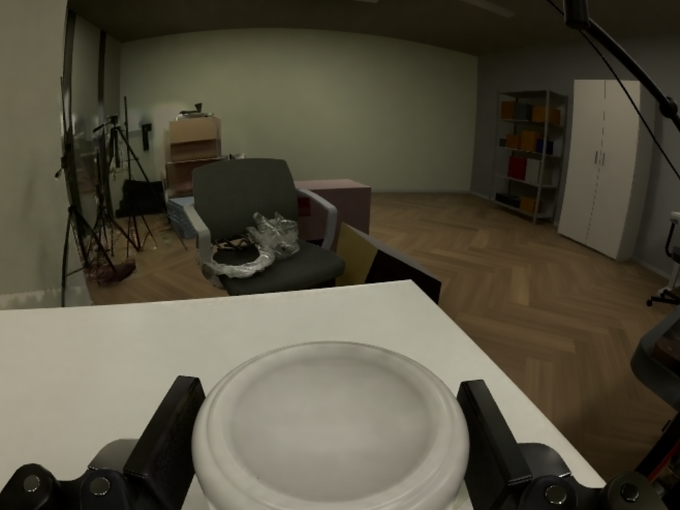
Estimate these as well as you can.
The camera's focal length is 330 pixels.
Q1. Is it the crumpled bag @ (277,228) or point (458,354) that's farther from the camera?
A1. The crumpled bag @ (277,228)

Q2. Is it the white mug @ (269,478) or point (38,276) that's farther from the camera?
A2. Point (38,276)

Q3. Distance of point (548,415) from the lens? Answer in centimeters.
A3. 99.4 cm

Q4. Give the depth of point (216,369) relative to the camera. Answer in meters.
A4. 0.265 m

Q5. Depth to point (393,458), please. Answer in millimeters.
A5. 59 mm

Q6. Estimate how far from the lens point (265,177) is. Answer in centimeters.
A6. 143.7 cm

